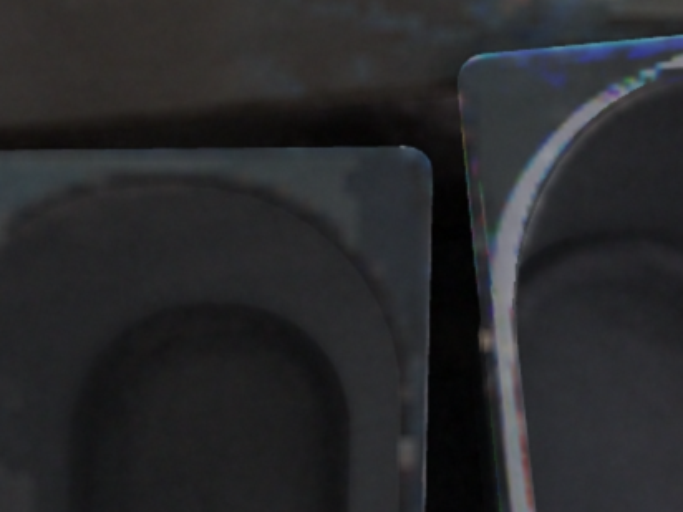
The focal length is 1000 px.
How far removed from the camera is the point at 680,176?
0.743 feet

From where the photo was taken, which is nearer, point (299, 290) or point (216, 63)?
point (216, 63)

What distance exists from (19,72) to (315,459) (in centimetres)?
12.6

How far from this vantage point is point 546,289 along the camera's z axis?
0.27 m

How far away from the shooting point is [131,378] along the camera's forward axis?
266 mm

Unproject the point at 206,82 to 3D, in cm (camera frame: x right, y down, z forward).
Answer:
(-2.6, -3.3, 19.0)

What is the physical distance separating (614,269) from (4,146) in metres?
0.16

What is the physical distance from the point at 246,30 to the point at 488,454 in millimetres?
107

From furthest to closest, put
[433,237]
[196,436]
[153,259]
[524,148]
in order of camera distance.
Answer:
[433,237] > [196,436] > [153,259] > [524,148]

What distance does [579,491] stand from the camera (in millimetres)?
259

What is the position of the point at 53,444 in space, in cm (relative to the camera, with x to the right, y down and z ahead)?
(-7.0, 4.6, 24.1)

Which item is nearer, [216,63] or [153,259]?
[216,63]

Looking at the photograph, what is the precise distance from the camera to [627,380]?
264 millimetres

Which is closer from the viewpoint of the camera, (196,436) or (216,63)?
(216,63)

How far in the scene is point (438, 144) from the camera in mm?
225

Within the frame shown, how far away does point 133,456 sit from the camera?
26.2cm

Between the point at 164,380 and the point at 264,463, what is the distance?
34 mm

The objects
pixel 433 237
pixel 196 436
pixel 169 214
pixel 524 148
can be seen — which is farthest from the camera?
pixel 433 237

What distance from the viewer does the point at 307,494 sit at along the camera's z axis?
26.1cm

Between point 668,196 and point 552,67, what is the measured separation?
77 millimetres

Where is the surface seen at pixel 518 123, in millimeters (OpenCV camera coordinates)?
(30, -23, 174)

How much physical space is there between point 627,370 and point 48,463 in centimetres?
14.9

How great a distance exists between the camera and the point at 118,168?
175 mm
